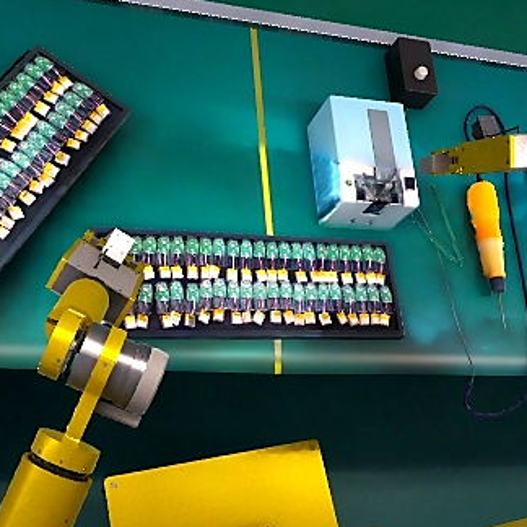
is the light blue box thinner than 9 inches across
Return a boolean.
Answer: True
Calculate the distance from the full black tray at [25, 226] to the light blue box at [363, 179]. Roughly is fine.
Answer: Around 20 inches.
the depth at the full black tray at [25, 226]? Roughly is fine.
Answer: Around 36 inches.
